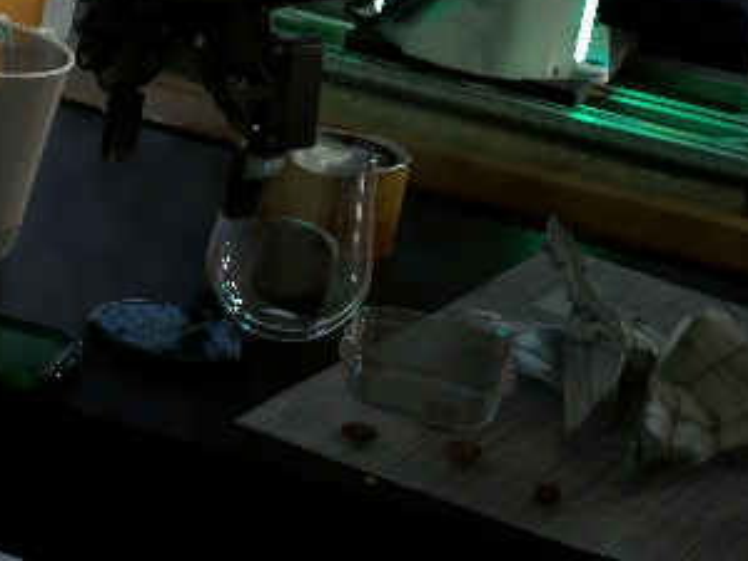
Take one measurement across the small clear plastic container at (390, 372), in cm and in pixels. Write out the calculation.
True size: about 9.1 cm
Opposite edges: (339, 350), (513, 385)
Size in the image = sqrt((513 - 339)^2 + (385 - 350)^2) = 177 px
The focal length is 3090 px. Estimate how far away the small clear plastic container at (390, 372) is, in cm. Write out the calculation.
Depth = focal length * true size / size in the image = 3090 * 9.1 / 177 = 158.9 cm
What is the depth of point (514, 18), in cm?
217.2
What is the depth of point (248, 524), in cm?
154.3
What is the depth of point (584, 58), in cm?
223.0
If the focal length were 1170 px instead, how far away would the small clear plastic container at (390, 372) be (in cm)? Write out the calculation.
Depth = focal length * true size / size in the image = 1170 * 9.1 / 177 = 60.2 cm
